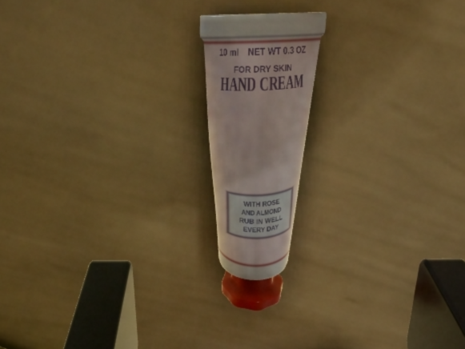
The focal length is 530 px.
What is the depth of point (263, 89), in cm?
12.7
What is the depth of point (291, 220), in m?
0.141
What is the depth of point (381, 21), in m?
0.127
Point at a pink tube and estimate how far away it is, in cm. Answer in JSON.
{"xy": [278, 70], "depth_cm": 12.7}
